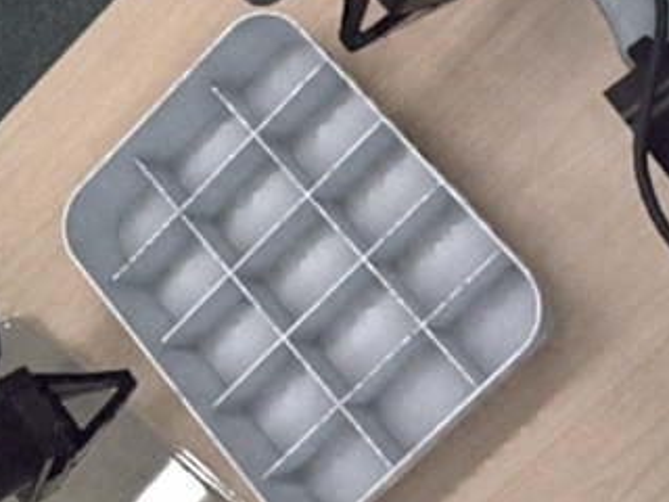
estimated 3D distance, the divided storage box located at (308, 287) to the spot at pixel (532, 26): 0.247 m
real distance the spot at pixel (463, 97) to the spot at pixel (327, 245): 0.146 m
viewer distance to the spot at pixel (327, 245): 0.975 m
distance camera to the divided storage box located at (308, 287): 0.977 m
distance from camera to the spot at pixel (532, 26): 0.941 m
